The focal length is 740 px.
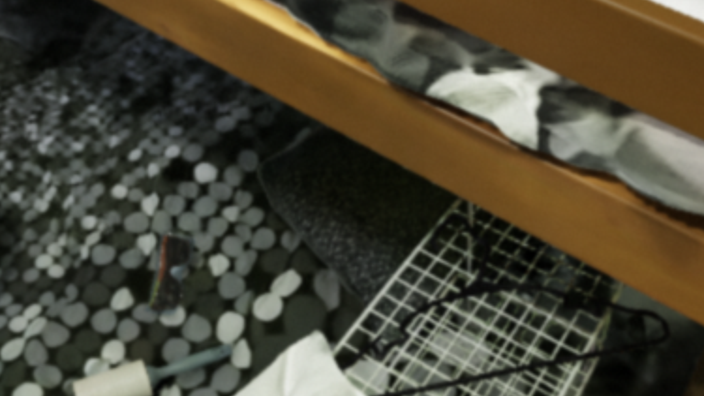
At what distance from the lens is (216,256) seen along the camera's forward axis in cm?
138.1

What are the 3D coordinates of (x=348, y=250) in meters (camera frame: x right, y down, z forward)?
(-0.004, 0.088, 1.251)

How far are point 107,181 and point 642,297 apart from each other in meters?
1.007

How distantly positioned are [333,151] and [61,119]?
58.5 cm

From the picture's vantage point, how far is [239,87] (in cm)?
164.1

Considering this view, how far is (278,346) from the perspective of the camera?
4.093 feet

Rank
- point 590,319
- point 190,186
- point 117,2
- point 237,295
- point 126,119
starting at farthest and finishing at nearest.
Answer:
point 126,119 → point 190,186 → point 237,295 → point 590,319 → point 117,2

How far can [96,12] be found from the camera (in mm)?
1835

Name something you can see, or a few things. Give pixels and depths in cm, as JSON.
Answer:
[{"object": "black clothes hanger", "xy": [472, 291], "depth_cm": 88.8}]

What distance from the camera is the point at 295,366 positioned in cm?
84.3

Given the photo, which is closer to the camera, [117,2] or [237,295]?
[117,2]

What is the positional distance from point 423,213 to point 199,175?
18.80 inches

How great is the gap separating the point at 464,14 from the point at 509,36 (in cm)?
3.5

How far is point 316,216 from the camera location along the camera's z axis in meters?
1.306

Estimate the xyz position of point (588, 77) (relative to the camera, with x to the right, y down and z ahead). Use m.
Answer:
(0.152, -0.077, 0.462)

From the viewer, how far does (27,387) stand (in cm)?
119.9

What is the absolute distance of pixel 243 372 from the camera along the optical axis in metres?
1.217

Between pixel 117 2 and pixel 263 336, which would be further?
pixel 263 336
